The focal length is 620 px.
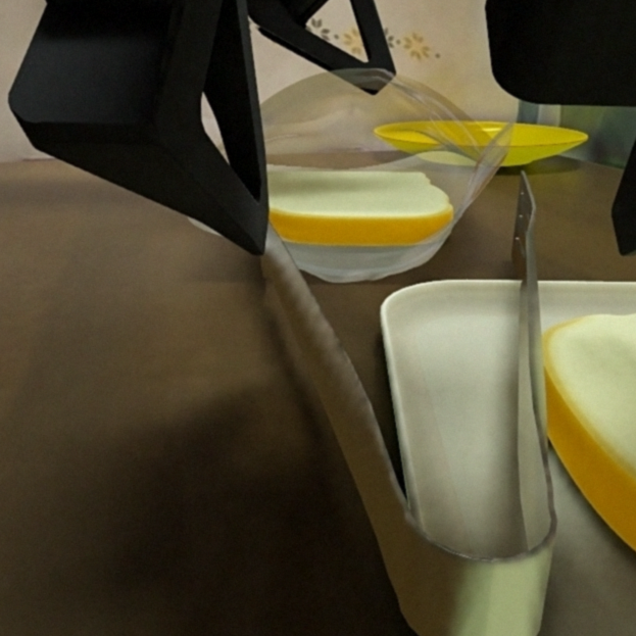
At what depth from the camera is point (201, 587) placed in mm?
110

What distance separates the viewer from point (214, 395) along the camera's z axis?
0.561ft

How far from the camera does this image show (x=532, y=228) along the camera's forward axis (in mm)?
215

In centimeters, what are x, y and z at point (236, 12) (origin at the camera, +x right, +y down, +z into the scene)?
(-1.6, -6.0, 11.9)

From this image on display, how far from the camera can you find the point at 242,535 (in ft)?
0.398

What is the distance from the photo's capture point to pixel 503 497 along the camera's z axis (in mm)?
127

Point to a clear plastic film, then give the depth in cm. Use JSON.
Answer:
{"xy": [330, 271], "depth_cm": 26.5}

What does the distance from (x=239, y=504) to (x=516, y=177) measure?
443 mm

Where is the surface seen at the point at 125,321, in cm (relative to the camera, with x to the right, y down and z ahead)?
(-6.8, 0.1, 21.9)

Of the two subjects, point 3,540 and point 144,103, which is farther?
point 3,540

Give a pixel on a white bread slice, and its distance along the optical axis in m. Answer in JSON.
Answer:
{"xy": [422, 206], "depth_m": 0.317}

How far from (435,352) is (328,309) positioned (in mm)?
53

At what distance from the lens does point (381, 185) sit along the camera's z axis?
1.224ft

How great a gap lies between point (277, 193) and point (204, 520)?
248 mm

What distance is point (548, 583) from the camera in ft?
0.349

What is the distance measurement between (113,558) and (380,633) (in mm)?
50

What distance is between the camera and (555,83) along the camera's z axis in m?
0.071

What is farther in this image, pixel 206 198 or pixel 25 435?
pixel 25 435

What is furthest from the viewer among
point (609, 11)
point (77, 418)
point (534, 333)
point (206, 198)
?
point (77, 418)
